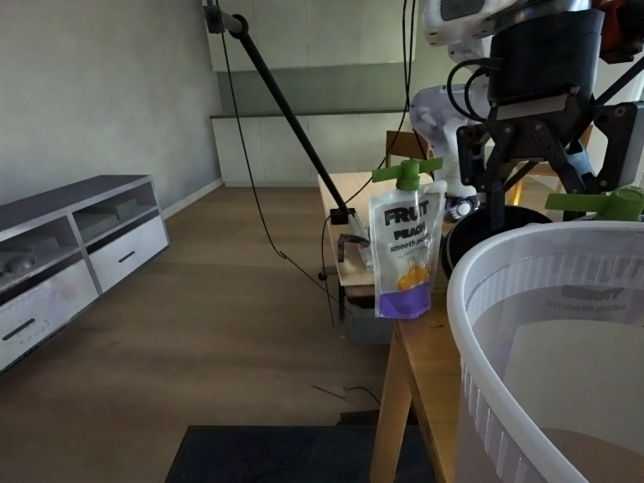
Input: i need the depth for the drink pouch at (401,259)
Answer in m. Number only.
Output: 0.255
Input: Okay, how far behind the surface at (392,204) does the surface at (351,314) sit, in m? Number only.
Output: 1.141
Input: Find which of the surface at (579,154) and the surface at (428,126) lies farther from the camera.
Output: surface at (428,126)
Input: Find the depth of the surface at (389,194). Answer in m. Number only.
Output: 0.242
